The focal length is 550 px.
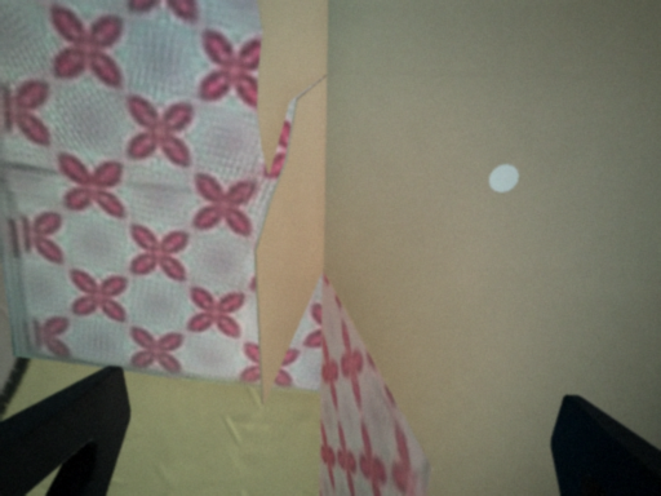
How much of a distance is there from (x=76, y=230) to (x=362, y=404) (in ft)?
0.325

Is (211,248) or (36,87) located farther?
(211,248)

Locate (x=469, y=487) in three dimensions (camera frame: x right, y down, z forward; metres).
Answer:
(0.055, 0.095, 0.216)

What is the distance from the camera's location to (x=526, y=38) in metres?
0.139

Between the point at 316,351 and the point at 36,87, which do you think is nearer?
the point at 36,87

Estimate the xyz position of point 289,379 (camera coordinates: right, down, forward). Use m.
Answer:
(-0.014, 0.046, 0.191)

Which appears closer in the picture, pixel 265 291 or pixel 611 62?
pixel 265 291

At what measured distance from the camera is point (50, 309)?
0.179 meters

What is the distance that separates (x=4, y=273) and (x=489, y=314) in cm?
15.5

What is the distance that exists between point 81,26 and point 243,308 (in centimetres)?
9.2

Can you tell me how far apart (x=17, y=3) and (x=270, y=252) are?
0.314ft

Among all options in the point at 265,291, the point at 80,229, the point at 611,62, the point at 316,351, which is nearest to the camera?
the point at 265,291

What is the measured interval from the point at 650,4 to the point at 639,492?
0.381ft

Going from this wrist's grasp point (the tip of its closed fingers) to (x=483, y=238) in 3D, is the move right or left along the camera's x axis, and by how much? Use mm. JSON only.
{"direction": "right", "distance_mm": 44}

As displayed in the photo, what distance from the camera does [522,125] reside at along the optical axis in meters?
0.149

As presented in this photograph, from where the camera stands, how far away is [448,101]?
14.6 centimetres

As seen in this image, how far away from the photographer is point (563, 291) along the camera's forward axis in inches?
6.79

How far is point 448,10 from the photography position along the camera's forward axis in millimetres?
136

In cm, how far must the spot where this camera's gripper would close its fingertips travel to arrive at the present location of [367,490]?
5.0

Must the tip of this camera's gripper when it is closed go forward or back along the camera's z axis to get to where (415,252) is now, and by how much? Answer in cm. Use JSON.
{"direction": "forward", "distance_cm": 5.2}

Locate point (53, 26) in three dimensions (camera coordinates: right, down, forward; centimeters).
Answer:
(-7.0, -5.6, 13.8)

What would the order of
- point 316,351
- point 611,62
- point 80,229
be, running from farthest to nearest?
point 316,351 > point 80,229 > point 611,62

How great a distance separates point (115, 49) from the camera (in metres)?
0.141

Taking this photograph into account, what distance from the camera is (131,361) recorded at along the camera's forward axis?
0.188 m

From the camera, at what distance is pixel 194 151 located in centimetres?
15.3

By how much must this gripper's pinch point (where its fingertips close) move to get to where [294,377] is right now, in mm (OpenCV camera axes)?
(-14, 13, 77)

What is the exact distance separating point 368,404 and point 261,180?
69mm
